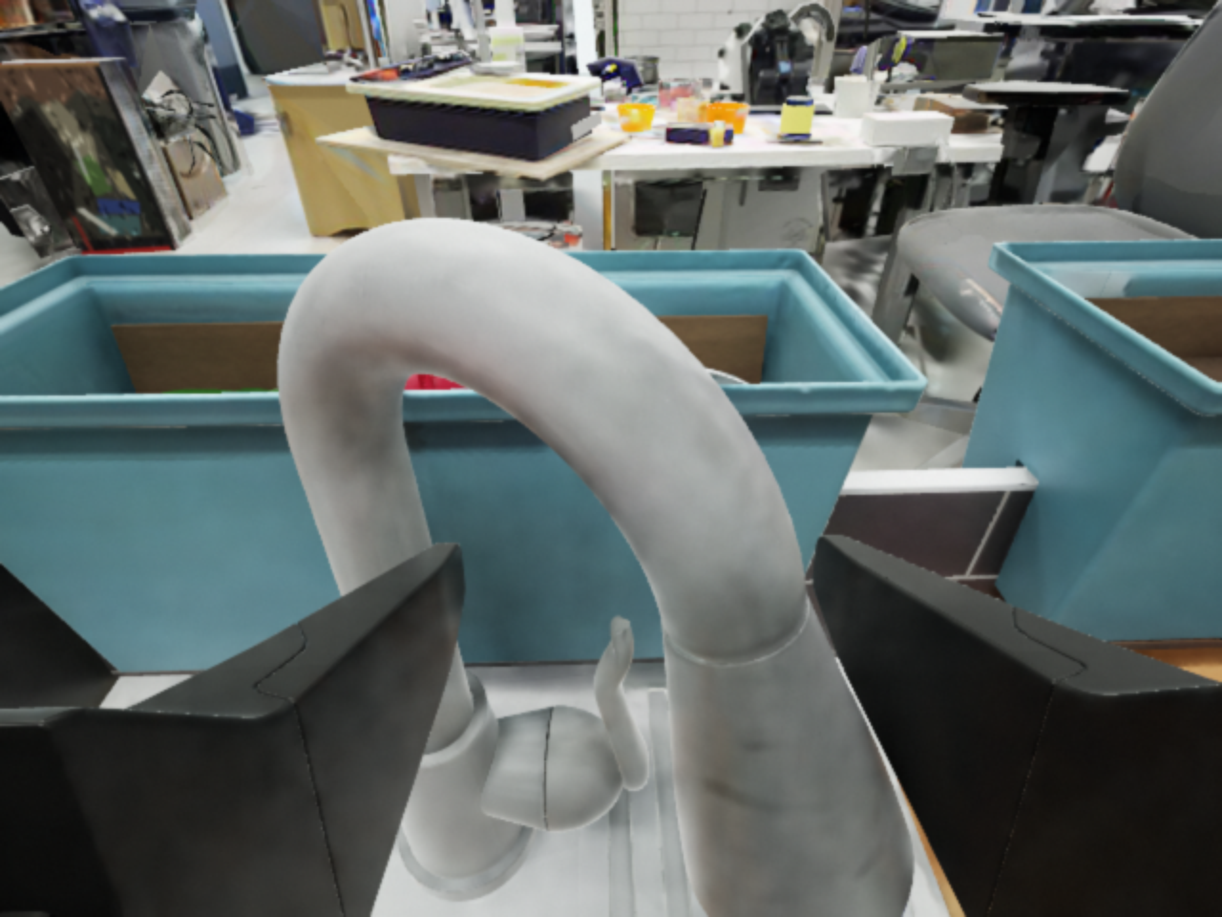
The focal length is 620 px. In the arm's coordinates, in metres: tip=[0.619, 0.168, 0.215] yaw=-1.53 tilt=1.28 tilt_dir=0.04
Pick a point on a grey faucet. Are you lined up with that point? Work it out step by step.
Grey faucet: pixel (493, 776)
Spot straight below the gripper: (628, 900)
Error right in the picture ≈ -0.040 m
Error up in the picture ≈ 0.016 m
Picture right, in the arm's axes = (cos(yaw), sin(yaw)) = (cos(-1.53), sin(-1.53)) = (0.041, -0.999)
Picture up, in the arm's axes = (-sin(yaw), cos(yaw)) = (0.999, 0.041)
Move = error right × picture right + error up × picture up = -0.040 × (0.041, -0.999) + 0.016 × (0.999, 0.041) = (0.014, 0.041) m
New position = tip + move = (0.619, 0.168) + (0.014, 0.041) = (0.633, 0.209) m
Length of the move = √(0.014² + 0.041²) = 0.043 m
Lined up (within 0.02 m)? 0.043 ≥ 0.02, so no
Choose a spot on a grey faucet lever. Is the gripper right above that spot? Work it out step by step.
Grey faucet lever: pixel (615, 746)
Spot straight below the gripper: (628, 900)
Error right in the picture ≈ -0.004 m
Error up in the picture ≈ 0.018 m
Picture right, in the arm's axes = (cos(yaw), sin(yaw)) = (cos(-1.53), sin(-1.53)) = (0.041, -0.999)
Picture up, in the arm's axes = (-sin(yaw), cos(yaw)) = (0.999, 0.041)
Move = error right × picture right + error up × picture up = -0.004 × (0.041, -0.999) + 0.018 × (0.999, 0.041) = (0.018, 0.005) m
New position = tip + move = (0.619, 0.168) + (0.018, 0.005) = (0.637, 0.173) m
Length of the move = √(0.018² + 0.005²) = 0.019 m
Lined up (within 0.02 m)? 0.019 < 0.02, so yes
